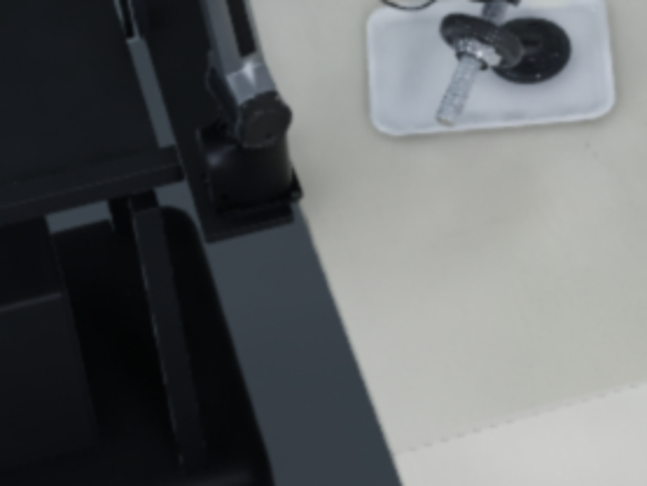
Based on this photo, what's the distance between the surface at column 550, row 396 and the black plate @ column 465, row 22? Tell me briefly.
My estimate is 1.4 ft.
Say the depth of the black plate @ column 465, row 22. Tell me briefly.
I'd say 14.0 ft.
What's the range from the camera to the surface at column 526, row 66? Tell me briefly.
About 14.4 ft from the camera.
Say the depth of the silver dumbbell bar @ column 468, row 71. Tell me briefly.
It's roughly 14.0 ft from the lens.
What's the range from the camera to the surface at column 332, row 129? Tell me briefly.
It's about 14.3 ft away.
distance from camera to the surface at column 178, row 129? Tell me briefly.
It's 14.2 ft away.
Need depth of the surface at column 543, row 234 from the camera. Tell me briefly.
About 13.9 ft.
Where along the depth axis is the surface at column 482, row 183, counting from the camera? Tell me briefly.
The surface at column 482, row 183 sits about 14.1 ft away.
